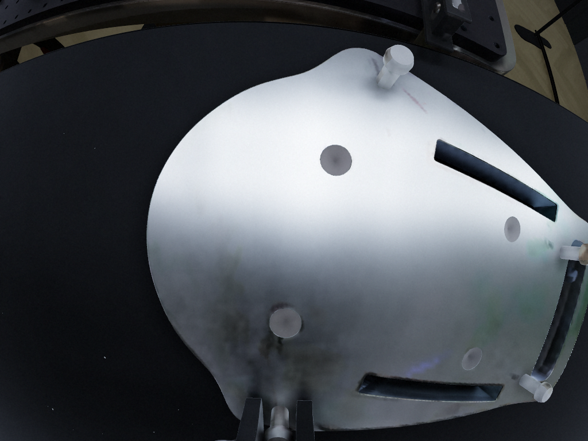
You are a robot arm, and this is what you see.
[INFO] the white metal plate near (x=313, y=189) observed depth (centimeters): 11.0
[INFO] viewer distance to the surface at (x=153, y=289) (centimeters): 12.9
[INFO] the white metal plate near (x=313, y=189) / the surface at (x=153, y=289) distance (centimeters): 9.6
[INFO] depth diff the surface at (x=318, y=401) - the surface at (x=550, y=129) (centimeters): -2.6
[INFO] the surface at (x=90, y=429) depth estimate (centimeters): 12.6
